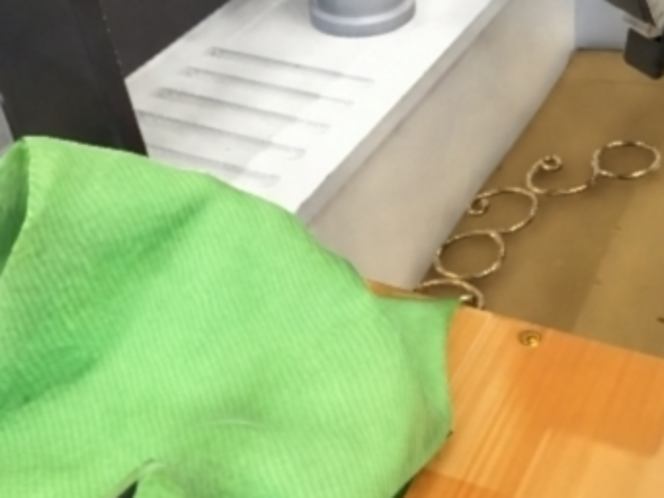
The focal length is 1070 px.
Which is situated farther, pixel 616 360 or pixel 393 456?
pixel 616 360

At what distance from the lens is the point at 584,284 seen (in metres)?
0.467

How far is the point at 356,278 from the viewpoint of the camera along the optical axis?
11.79 inches

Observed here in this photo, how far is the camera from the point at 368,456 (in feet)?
0.842

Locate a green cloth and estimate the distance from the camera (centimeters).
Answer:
(53, 463), 28.9 centimeters

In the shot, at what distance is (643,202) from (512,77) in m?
0.100

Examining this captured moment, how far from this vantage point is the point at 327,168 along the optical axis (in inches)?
15.71

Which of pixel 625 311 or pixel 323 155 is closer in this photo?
pixel 323 155

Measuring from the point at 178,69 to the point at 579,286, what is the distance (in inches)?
7.84

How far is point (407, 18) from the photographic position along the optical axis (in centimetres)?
47.9

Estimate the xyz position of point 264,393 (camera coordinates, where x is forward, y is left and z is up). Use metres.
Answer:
(0.286, 0.017, -0.037)

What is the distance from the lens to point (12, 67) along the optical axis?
35.6cm

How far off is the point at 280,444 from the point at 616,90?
390mm

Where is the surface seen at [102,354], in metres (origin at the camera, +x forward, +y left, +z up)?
(0.302, 0.060, -0.028)

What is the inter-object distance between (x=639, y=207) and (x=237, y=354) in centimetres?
26.7

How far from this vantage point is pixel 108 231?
0.290m

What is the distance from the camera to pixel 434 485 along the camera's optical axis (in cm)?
28.1
